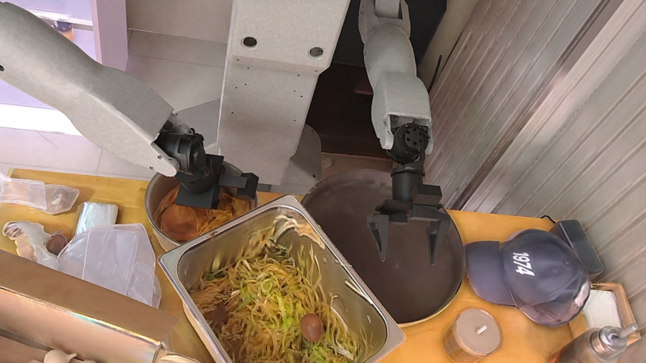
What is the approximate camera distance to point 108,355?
87.0 cm

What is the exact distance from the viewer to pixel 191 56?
8.032ft

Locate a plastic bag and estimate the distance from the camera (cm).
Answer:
(57,198), 105.4 cm

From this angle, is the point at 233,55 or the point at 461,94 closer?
the point at 233,55

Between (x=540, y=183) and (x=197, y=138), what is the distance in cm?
98.0

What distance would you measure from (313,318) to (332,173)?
1281 mm

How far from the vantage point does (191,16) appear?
242.0cm

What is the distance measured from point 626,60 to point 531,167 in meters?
0.40

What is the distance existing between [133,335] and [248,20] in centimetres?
53.7

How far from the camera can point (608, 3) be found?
114.7 cm

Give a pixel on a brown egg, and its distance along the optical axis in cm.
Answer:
(308, 321), 99.6 cm

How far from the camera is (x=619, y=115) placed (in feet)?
4.15

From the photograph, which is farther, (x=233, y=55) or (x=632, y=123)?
(x=632, y=123)

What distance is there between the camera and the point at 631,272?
1.17m

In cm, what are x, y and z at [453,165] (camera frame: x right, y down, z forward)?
(39.4, -4.9, 176.9)

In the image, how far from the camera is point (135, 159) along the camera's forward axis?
897 millimetres

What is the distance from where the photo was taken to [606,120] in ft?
4.28

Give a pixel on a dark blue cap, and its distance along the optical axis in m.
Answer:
[561,292], 1.131 m

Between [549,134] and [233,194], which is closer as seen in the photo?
[233,194]

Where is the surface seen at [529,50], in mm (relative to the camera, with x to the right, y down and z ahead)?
(498, -317, 1409)

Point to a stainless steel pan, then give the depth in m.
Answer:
(213, 251), 0.986 m
